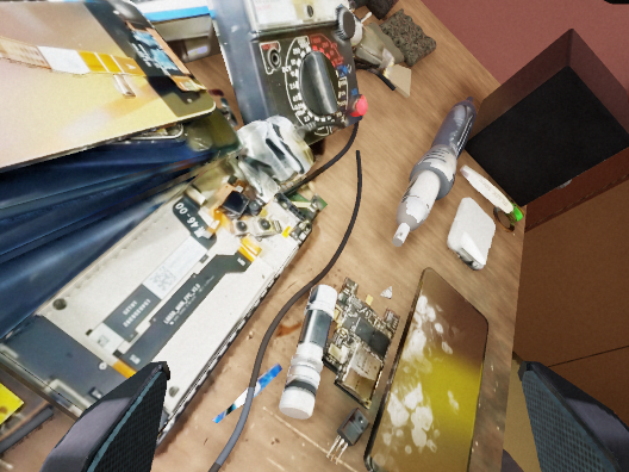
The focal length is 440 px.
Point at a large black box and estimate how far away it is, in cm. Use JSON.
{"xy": [523, 132], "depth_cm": 42.4}
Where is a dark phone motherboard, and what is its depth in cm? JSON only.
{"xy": [349, 349], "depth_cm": 25.7}
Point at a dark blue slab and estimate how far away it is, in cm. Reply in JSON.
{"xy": [10, 284], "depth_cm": 16.4}
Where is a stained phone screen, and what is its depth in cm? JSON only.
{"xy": [425, 358], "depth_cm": 29.0}
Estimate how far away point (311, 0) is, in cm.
27.8
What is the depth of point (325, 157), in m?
0.33
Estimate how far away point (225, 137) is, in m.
0.24
